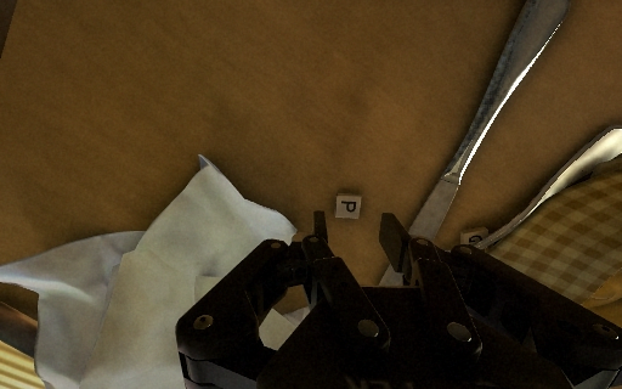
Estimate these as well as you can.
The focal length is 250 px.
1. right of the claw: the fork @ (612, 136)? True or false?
True
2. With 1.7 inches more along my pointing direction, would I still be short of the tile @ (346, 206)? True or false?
False
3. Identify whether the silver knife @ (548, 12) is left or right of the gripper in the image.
Right!
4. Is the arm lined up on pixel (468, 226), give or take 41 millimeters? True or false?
False
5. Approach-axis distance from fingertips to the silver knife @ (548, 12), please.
I'd say 1.6 centimeters.
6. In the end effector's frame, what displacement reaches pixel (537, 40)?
It's 10.8 centimeters right, 11.3 centimeters up and 1.6 centimeters forward.
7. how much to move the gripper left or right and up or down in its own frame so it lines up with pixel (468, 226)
The alignment correction needed for pixel (468, 226) in the gripper's own frame is 9.9 centimeters right and 1.6 centimeters down.
